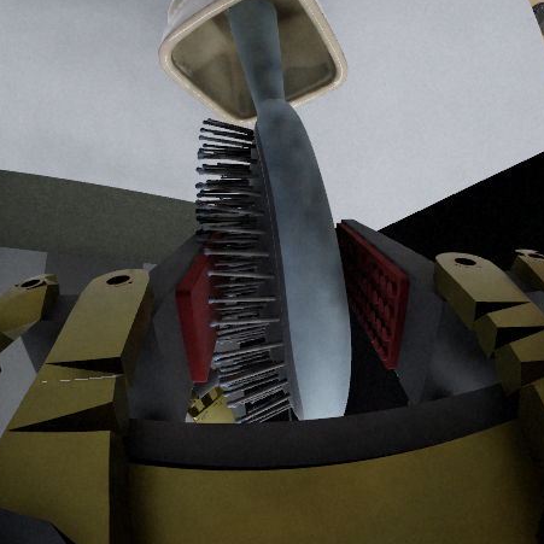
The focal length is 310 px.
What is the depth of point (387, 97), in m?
0.283
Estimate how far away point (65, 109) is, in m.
0.242
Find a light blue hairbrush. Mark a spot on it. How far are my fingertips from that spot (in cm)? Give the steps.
Where the fingertips would meet: at (281, 255), depth: about 11.0 cm
Light blue hairbrush: at (311, 381), depth: about 6.6 cm
Ahead = object depth - fingertip depth = 6.6 - 11.0 = -4.4 cm
Right of the fingertips: about 0.5 cm
Down from the fingertips: about 3.0 cm
Straight-line distance = sqrt(ahead^2 + right^2 + down^2) = sqrt((-4.4)^2 + 0.5^2 + 3.0^2) = 5.3 cm
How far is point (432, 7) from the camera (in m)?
0.172
